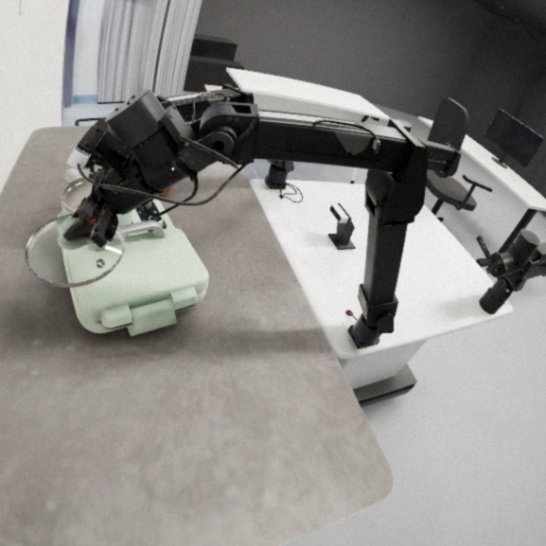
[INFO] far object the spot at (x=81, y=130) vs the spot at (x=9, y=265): the spot at (x=81, y=130)
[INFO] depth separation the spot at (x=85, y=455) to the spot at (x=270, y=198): 64 centimeters
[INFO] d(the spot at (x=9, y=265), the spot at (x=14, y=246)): 6 centimeters
